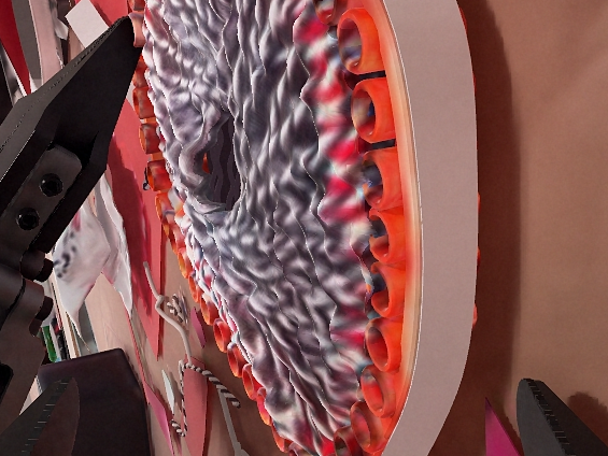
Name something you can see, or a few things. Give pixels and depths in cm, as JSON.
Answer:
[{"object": "white strand", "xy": [187, 342], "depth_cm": 30.8}, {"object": "crumpled white tissue", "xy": [86, 231], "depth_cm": 36.4}]

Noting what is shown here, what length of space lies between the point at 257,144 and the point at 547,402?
0.206 ft

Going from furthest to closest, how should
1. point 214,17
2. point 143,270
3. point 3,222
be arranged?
point 143,270 > point 3,222 > point 214,17

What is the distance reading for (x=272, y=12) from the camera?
4.66 inches

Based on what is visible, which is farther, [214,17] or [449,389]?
[214,17]

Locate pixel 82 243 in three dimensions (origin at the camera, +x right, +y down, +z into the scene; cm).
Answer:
(-10.1, 0.7, 36.5)

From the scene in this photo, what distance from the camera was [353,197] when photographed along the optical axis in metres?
0.114

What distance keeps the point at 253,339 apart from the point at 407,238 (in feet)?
0.211

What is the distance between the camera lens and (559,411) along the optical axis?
95 millimetres

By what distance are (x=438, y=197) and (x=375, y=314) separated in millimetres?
23

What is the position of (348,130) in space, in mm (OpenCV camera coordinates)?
(6, -14, 111)

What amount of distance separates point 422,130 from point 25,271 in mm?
132

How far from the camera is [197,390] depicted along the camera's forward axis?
30.9 centimetres

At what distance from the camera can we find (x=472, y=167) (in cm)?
10.7

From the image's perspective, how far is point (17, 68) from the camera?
0.439 m

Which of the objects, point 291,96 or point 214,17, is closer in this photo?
point 291,96

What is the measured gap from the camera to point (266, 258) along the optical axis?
0.146 m

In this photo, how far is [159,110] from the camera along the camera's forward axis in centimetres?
18.3
